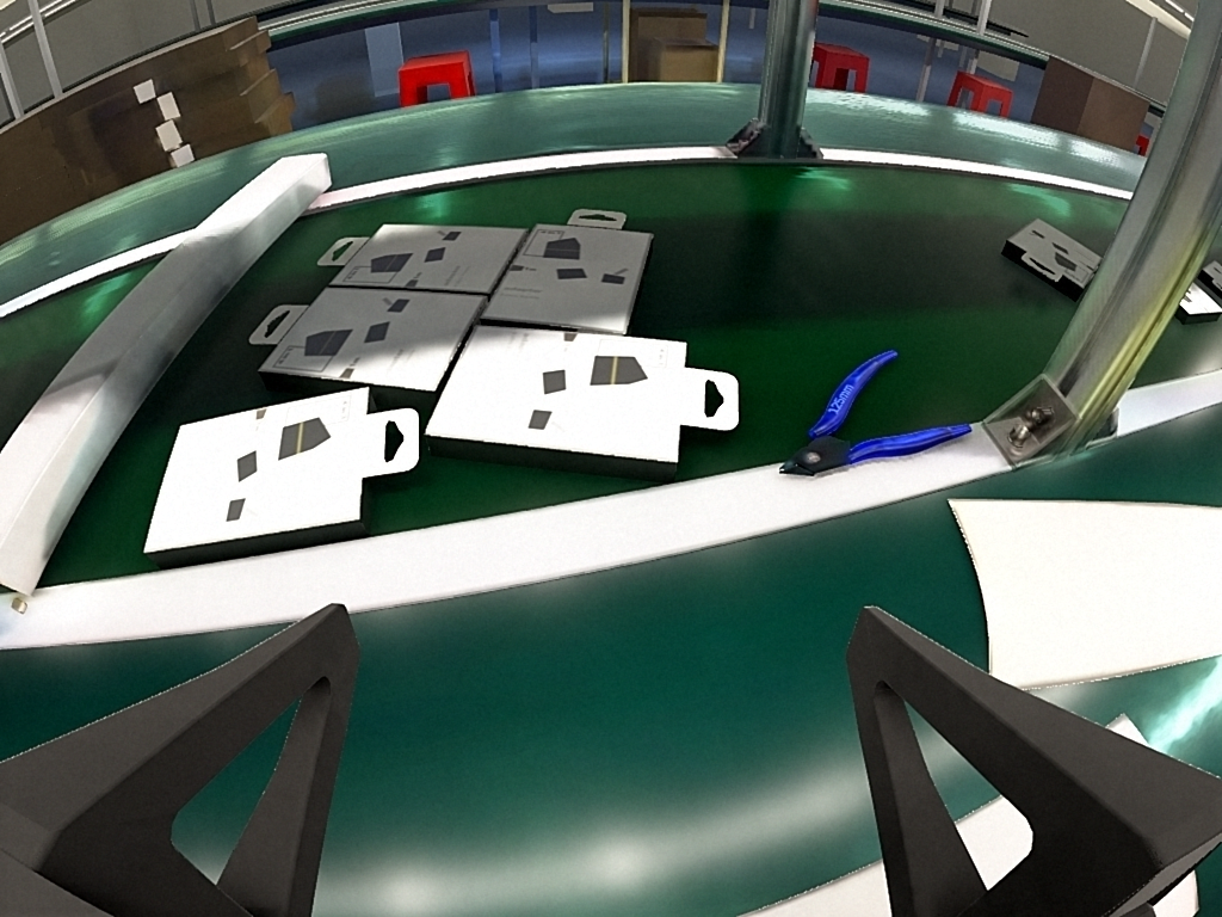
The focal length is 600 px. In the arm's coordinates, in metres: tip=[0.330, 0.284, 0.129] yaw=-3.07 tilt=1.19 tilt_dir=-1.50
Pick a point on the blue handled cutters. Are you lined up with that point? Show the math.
Blue handled cutters: at (831, 457)
Spot straight below the gripper: (603, 768)
Gap right in the image ≈ 0.121 m
Gap up in the image ≈ 0.152 m
Image right, in the arm's axes = (cos(yaw), sin(yaw)) = (cos(-3.07), sin(-3.07)) = (-0.997, -0.072)
Image up, in the arm's axes = (-sin(yaw), cos(yaw)) = (0.072, -0.997)
Move = gap right · image right + gap up · image up = 0.121 · (-0.997, -0.072) + 0.152 · (0.072, -0.997) = (-0.110, -0.160) m
New position = tip + move = (0.330, 0.284) + (-0.110, -0.160) = (0.220, 0.124) m
Length of the move = √((-0.110)² + (-0.160)²) = 0.194 m
Lined up (within 0.02 m)? 0.194 ≥ 0.02, so no
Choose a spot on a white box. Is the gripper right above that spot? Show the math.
White box: at (238, 503)
Spot straight below the gripper: (603, 768)
Gap right in the image ≈ -0.192 m
Gap up in the image ≈ 0.114 m
Image right, in the arm's axes = (cos(yaw), sin(yaw)) = (cos(-3.07), sin(-3.07)) = (-0.997, -0.072)
Image up, in the arm's axes = (-sin(yaw), cos(yaw)) = (0.072, -0.997)
Move = gap right · image right + gap up · image up = -0.192 · (-0.997, -0.072) + 0.114 · (0.072, -0.997) = (0.200, -0.100) m
New position = tip + move = (0.330, 0.284) + (0.200, -0.100) = (0.530, 0.184) m
Length of the move = √(0.200² + (-0.100)²) = 0.224 m
Lined up (within 0.02 m)? 0.224 ≥ 0.02, so no
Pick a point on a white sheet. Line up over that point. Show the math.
White sheet: at (1127, 582)
Spot straight below the gripper: (603, 768)
Gap right in the image ≈ 0.305 m
Gap up in the image ≈ 0.063 m
Image right, in the arm's axes = (cos(yaw), sin(yaw)) = (cos(-3.07), sin(-3.07)) = (-0.997, -0.072)
Image up, in the arm's axes = (-sin(yaw), cos(yaw)) = (0.072, -0.997)
Move = gap right · image right + gap up · image up = 0.305 · (-0.997, -0.072) + 0.063 · (0.072, -0.997) = (-0.300, -0.085) m
New position = tip + move = (0.330, 0.284) + (-0.300, -0.085) = (0.030, 0.199) m
Length of the move = √((-0.300)² + (-0.085)²) = 0.312 m
Lined up to begin with (within 0.02 m)? 0.312 ≥ 0.02, so no
